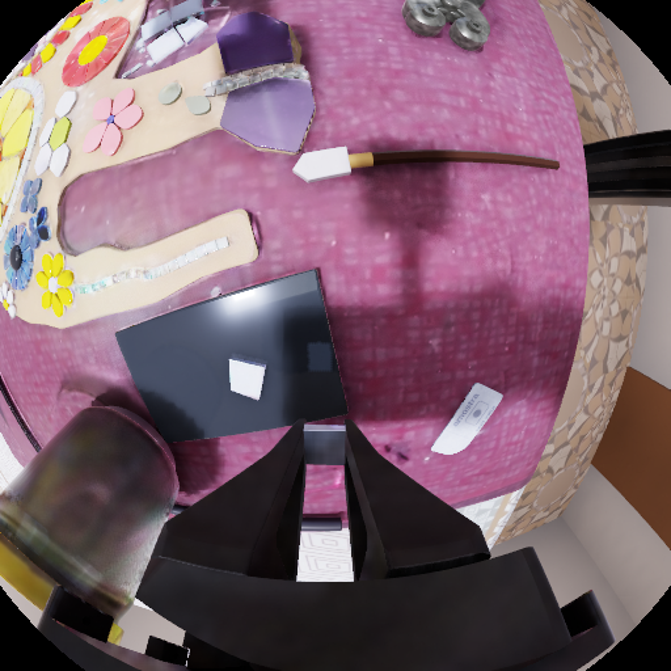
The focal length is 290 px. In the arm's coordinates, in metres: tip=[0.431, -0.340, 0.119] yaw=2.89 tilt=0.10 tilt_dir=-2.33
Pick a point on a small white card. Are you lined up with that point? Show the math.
Small white card: at (471, 409)
Spot straight below the gripper: (322, 388)
Gap right in the image ≈ 0.095 m
Gap up in the image ≈ -0.023 m
Image right, in the arm's axes = (cos(yaw), sin(yaw)) = (cos(2.89), sin(2.89)) = (-0.969, 0.249)
Image up, in the arm's axes = (-sin(yaw), cos(yaw)) = (-0.249, -0.969)
Move = gap right × image right + gap up × image up = 0.095 × (-0.969, 0.249) + (-0.023) × (-0.249, -0.969) = (-0.086, 0.046) m
New position = tip + move = (0.431, -0.340) + (-0.086, 0.046) = (0.345, -0.294) m
Length of the move = √((-0.086)² + 0.046²) = 0.098 m
Lined up (within 0.02 m)? 0.098 ≥ 0.02, so no
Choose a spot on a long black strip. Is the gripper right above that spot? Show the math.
Long black strip: at (37, 447)
Spot straight below the gripper: (322, 388)
Gap right in the image ≈ -0.285 m
Gap up in the image ≈ -0.081 m
Image right, in the arm's axes = (cos(yaw), sin(yaw)) = (cos(2.89), sin(2.89)) = (-0.969, 0.249)
Image up, in the arm's axes = (-sin(yaw), cos(yaw)) = (-0.249, -0.969)
Move = gap right × image right + gap up × image up = -0.285 × (-0.969, 0.249) + (-0.081) × (-0.249, -0.969) = (0.296, 0.008) m
New position = tip + move = (0.431, -0.340) + (0.296, 0.008) = (0.727, -0.332) m
Length of the move = √(0.296² + 0.008²) = 0.296 m
Lined up (within 0.02 m)? 0.296 ≥ 0.02, so no
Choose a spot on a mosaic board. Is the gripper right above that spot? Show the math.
Mosaic board: at (239, 95)
Spot straight below the gripper: (322, 388)
Gap right in the image ≈ -0.040 m
Gap up in the image ≈ 0.152 m
Image right, in the arm's axes = (cos(yaw), sin(yaw)) = (cos(2.89), sin(2.89)) = (-0.969, 0.249)
Image up, in the arm's axes = (-sin(yaw), cos(yaw)) = (-0.249, -0.969)
Move = gap right × image right + gap up × image up = -0.040 × (-0.969, 0.249) + 0.152 × (-0.249, -0.969) = (0.001, -0.157) m
New position = tip + move = (0.431, -0.340) + (0.001, -0.157) = (0.432, -0.497) m
Length of the move = √(0.001² + (-0.157)²) = 0.157 m
Lined up (within 0.02 m)? 0.157 ≥ 0.02, so no
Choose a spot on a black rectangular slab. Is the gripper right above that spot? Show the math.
Black rectangular slab: at (177, 396)
Spot straight below the gripper: (322, 388)
Gap right in the image ≈ -0.084 m
Gap up in the image ≈ -0.006 m
Image right, in the arm's axes = (cos(yaw), sin(yaw)) = (cos(2.89), sin(2.89)) = (-0.969, 0.249)
Image up, in the arm's axes = (-sin(yaw), cos(yaw)) = (-0.249, -0.969)
Move = gap right × image right + gap up × image up = -0.084 × (-0.969, 0.249) + (-0.006) × (-0.249, -0.969) = (0.083, -0.015) m
New position = tip + move = (0.431, -0.340) + (0.083, -0.015) = (0.514, -0.355) m
Length of the move = √(0.083² + (-0.015)²) = 0.084 m
Lined up (within 0.02 m)? 0.084 ≥ 0.02, so no
